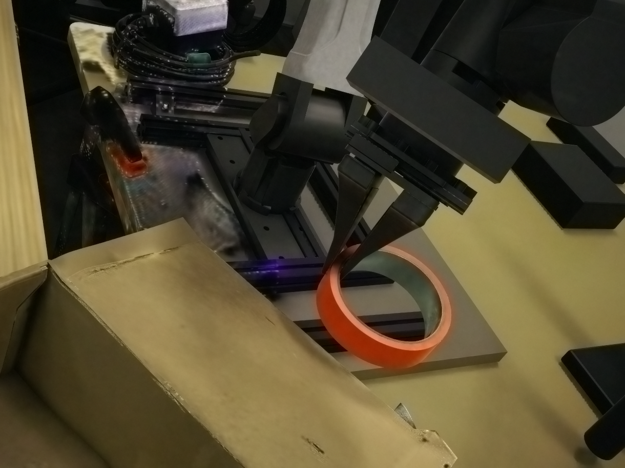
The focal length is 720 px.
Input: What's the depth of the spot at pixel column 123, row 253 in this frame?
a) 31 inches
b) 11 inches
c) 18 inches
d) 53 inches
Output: c
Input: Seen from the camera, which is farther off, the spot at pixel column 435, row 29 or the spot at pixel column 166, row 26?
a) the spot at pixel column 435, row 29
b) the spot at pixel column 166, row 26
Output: a
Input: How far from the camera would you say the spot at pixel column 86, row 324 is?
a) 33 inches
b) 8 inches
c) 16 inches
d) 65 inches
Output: c
